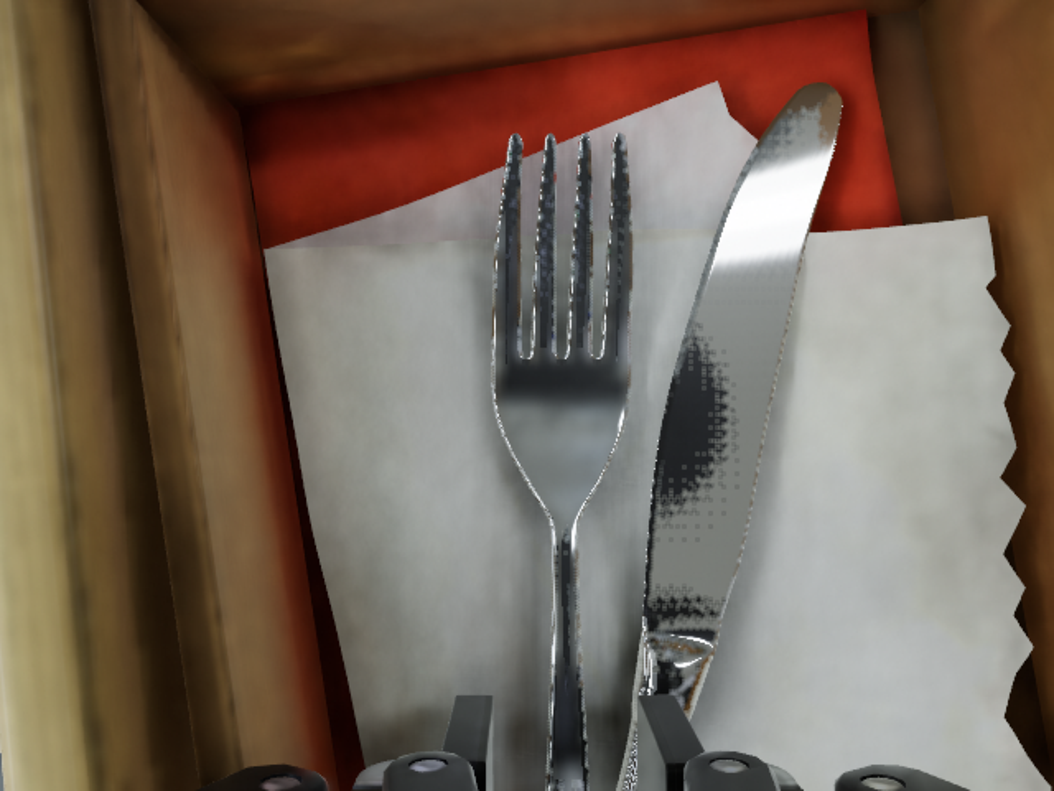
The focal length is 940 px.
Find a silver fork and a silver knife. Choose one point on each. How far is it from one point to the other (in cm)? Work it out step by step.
Silver fork: pixel (555, 397), depth ≈ 18.3 cm
Silver knife: pixel (804, 140), depth ≈ 18.6 cm
Difference across the image ≈ 7.1 cm
Depth difference = 18.6 − 18.3 = 0.3 cm
Total distance = √(difference across the image² + depth difference²) = √(7.1² + 0.3²) = 7.1 cm
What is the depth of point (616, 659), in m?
0.185
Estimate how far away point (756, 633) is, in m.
0.185
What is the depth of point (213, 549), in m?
0.139
